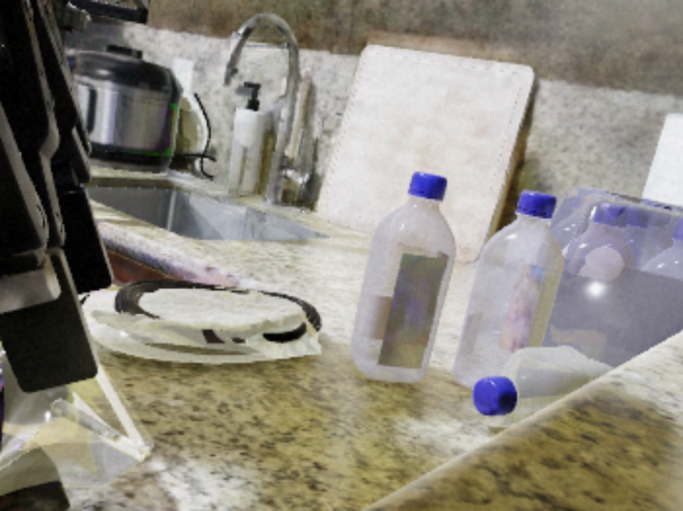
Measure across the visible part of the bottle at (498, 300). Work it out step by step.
Actual size ≈ 7.1 cm
Endpoints: (470, 294), (550, 313)
Size in pixels = √((550 - 470)² + (313 - 294)²) = 82 px
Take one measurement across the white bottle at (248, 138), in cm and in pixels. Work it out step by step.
Actual size ≈ 24.5 cm
Endpoints: (242, 196), (254, 82)
Size in pixels = √((254 - 242)² + (196 - 82)²) = 115 px
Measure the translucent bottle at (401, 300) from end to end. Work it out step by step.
Actual size ≈ 15.8 cm
Endpoints: (383, 380), (425, 199)
Size in pixels = √((425 - 383)² + (380 - 199)²) = 186 px
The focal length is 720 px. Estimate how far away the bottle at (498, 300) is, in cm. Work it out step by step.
Distance from the camera = focal length × actual size / size in pixels = 720 × 7.1 / 82 = 62.3 cm
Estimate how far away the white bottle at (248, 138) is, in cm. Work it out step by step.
Distance from the camera = focal length × actual size / size in pixels = 720 × 24.5 / 115 = 153.4 cm
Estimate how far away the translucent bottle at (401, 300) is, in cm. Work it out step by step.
Distance from the camera = focal length × actual size / size in pixels = 720 × 15.8 / 186 = 61.2 cm
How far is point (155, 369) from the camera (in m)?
0.561
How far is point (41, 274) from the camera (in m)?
0.176
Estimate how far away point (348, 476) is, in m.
0.452
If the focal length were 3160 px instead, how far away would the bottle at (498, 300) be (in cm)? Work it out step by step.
Distance from the camera = focal length × actual size / size in pixels = 3160 × 7.1 / 82 = 273.6 cm
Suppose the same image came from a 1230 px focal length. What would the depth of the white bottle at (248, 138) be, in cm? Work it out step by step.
Distance from the camera = focal length × actual size / size in pixels = 1230 × 24.5 / 115 = 262.0 cm
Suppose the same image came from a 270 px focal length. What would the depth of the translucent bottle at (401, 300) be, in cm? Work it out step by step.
Distance from the camera = focal length × actual size / size in pixels = 270 × 15.8 / 186 = 22.9 cm
